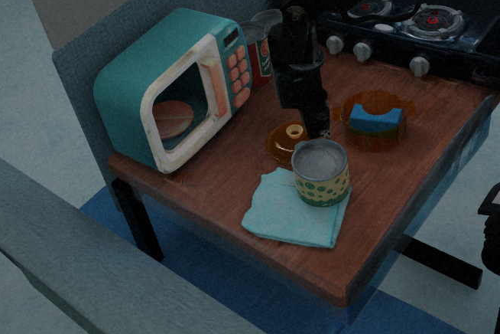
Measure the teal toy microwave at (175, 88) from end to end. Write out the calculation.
Actual size: about 24.1 cm
Edges: (111, 142), (243, 32)
Apparent size = sqrt((243 - 111)^2 + (142 - 32)^2) = 172 px
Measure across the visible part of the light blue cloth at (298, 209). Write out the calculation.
Actual size: about 11.7 cm
Edges: (252, 198), (342, 220)
Apparent size = sqrt((342 - 252)^2 + (220 - 198)^2) = 93 px
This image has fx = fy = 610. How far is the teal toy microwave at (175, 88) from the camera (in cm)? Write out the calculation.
Distance from the camera = focal length * actual size / apparent size = 610 * 24.1 / 172 = 85.5 cm
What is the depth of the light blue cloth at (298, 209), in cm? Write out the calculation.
Distance from the camera = focal length * actual size / apparent size = 610 * 11.7 / 93 = 76.7 cm
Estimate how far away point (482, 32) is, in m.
0.892
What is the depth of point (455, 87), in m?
0.878
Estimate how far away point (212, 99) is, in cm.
86.4
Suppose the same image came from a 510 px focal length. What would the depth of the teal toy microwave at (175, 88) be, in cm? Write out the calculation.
Distance from the camera = focal length * actual size / apparent size = 510 * 24.1 / 172 = 71.5 cm
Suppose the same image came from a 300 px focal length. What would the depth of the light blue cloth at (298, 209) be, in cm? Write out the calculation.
Distance from the camera = focal length * actual size / apparent size = 300 * 11.7 / 93 = 37.7 cm
